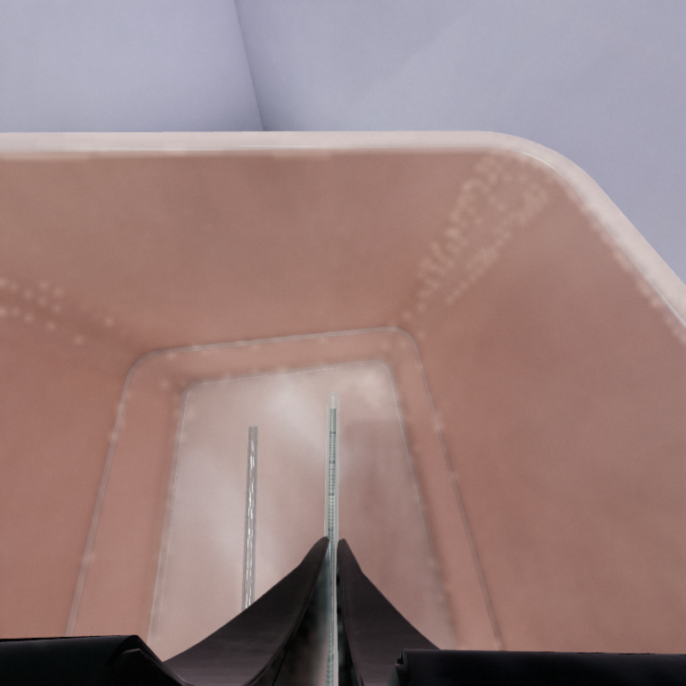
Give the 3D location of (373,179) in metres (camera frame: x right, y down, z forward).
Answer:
(0.009, -0.050, 0.069)

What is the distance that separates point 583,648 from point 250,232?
166mm

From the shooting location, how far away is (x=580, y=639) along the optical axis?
0.068 meters

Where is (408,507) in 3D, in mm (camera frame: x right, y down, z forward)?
(44, 110, 151)

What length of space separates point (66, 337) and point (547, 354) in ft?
0.629

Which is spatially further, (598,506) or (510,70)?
(510,70)

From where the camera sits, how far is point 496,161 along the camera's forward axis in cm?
6.9

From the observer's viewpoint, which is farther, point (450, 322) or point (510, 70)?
point (510, 70)

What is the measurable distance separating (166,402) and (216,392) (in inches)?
1.19

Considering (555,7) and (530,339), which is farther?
(555,7)

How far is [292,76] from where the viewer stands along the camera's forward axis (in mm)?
249

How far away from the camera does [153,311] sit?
4.24 inches

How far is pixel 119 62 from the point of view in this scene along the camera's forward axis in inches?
8.26

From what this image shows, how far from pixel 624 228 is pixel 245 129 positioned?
1.403ft

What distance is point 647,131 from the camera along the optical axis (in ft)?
0.417

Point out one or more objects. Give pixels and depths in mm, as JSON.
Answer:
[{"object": "clear glassware", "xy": [247, 541], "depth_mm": 130}]

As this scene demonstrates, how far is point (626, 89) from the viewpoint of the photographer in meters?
0.123

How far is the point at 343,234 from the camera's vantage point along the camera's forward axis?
85 mm
